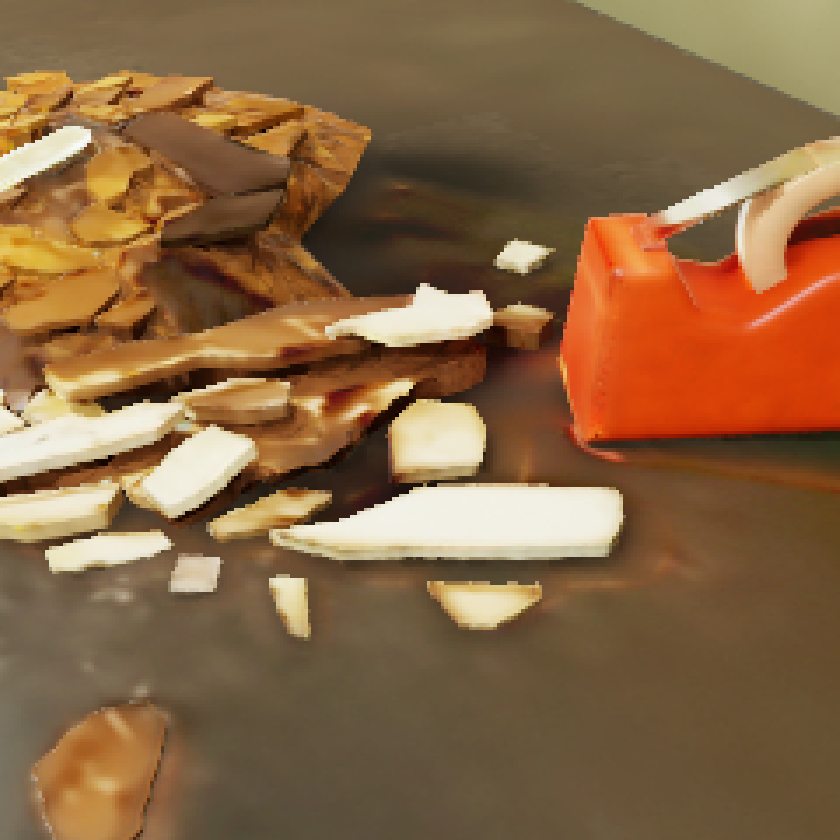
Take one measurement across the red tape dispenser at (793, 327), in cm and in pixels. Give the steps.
Actual span: about 12.0 cm
Edge pixels: (785, 154), (798, 430)
Span in pixels = sqrt((798 - 785)^2 + (430 - 154)^2) = 276 px
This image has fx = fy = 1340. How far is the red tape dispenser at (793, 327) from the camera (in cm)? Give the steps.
Depth = focal length * actual span / span in pixels = 1340 * 12.0 / 276 = 58.3 cm
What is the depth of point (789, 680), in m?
0.468
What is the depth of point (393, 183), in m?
0.857
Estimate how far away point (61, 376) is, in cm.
61.7
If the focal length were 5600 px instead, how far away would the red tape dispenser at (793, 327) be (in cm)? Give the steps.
Depth = focal length * actual span / span in pixels = 5600 * 12.0 / 276 = 243.5 cm
